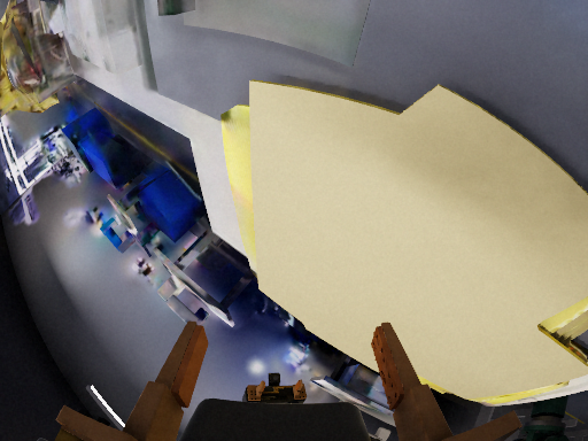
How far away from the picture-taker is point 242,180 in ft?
1.032

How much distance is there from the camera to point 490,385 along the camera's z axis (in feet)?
0.913

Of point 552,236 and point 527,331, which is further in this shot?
point 527,331

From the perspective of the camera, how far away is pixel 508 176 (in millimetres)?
121

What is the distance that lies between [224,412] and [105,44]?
18.20 inches

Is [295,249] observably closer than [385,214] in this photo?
No

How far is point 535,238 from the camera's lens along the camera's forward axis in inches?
5.02

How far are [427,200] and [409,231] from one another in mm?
39

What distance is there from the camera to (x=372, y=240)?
23.8 centimetres

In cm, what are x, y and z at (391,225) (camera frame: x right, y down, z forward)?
(8.3, 0.4, 21.2)

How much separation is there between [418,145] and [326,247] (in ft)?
0.556

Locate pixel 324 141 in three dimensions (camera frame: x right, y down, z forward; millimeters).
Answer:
(24, -62, 196)

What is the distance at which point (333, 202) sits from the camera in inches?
9.32

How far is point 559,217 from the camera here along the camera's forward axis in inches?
4.19

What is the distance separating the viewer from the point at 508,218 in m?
0.136

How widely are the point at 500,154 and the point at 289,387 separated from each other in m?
0.602
